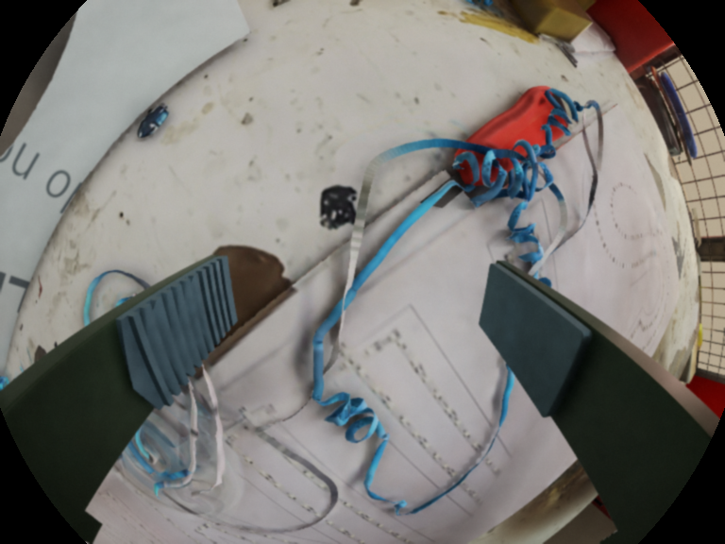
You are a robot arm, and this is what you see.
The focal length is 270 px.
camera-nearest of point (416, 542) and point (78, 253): Point (78, 253)
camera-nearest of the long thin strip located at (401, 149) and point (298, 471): The long thin strip located at (401, 149)
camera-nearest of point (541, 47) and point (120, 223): Point (120, 223)
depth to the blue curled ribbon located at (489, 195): 0.149 meters
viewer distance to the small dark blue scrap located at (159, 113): 0.142 meters
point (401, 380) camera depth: 0.165 meters
